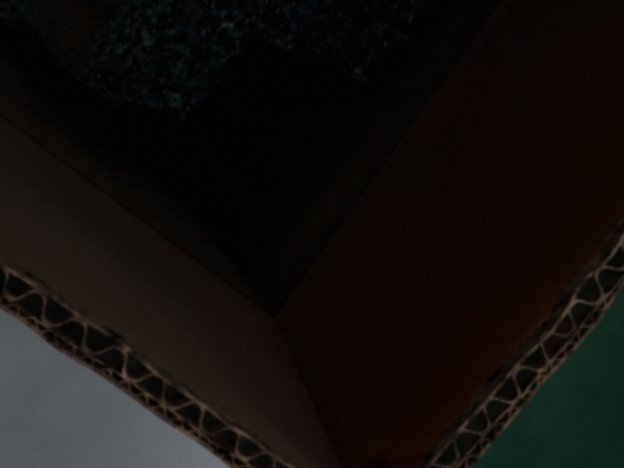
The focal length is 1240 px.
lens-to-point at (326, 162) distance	13.9 inches
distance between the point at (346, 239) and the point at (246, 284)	1.7 inches
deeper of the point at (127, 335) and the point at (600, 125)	the point at (600, 125)
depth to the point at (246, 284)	13.6 inches
